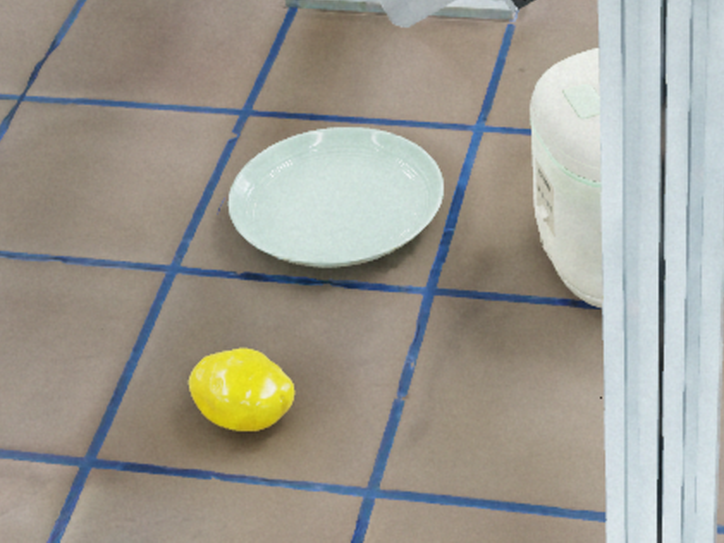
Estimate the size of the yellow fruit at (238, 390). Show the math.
Physical size ~ 6.8 cm
Edge pixels: (209, 420), (269, 360)
Size in pixels = sqrt((269 - 209)**2 + (420 - 360)**2) = 85 px
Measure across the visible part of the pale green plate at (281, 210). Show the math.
Physical size ~ 19.7 cm
Edge pixels: (229, 197), (441, 197)
Size in pixels = 441 - 229 = 212 px
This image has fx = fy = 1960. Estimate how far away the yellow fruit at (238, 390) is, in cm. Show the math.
Distance = focal length * physical size / size in pixels = 1960 * 6.8 / 85 = 156.8 cm
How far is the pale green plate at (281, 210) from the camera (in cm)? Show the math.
Distance = focal length * physical size / size in pixels = 1960 * 19.7 / 212 = 182.1 cm
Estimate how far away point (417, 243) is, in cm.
177.7
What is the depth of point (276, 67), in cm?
201.3
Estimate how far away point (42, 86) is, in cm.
201.3
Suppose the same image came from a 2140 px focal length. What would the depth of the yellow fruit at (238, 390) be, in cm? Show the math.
Distance = focal length * physical size / size in pixels = 2140 * 6.8 / 85 = 171.2 cm
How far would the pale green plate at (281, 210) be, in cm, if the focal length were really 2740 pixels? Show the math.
Distance = focal length * physical size / size in pixels = 2740 * 19.7 / 212 = 254.6 cm
